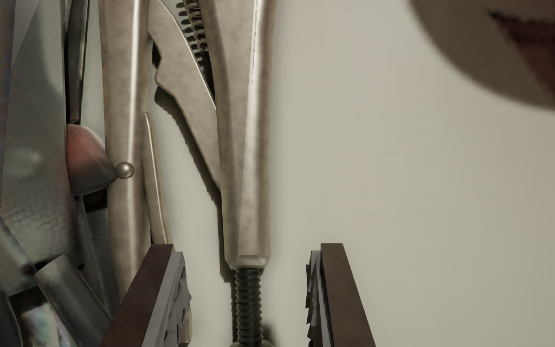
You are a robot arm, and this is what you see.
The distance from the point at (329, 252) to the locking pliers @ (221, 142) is six centimetres.
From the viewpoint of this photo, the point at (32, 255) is thirteen centimetres away.
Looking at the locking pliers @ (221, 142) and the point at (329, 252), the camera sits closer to the point at (329, 252).
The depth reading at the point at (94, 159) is fourteen centimetres.
